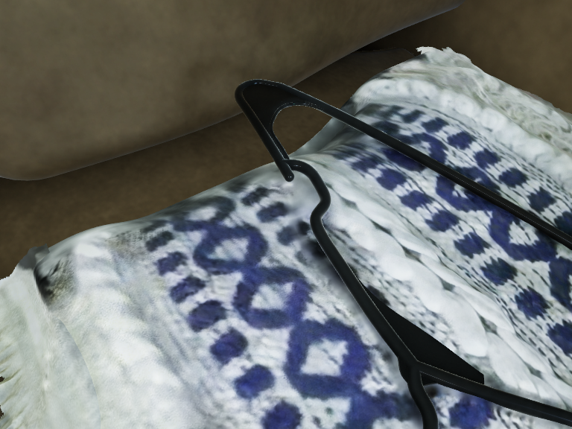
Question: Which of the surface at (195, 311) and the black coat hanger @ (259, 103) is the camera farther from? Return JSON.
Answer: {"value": "black coat hanger @ (259, 103)"}

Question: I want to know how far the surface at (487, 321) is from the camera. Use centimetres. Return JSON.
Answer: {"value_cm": 23.9}

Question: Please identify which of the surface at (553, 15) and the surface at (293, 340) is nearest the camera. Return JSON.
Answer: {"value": "surface at (293, 340)"}

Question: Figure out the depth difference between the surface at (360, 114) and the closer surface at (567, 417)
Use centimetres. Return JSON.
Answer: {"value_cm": 19.3}

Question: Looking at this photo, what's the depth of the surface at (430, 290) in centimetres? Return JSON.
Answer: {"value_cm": 24.8}

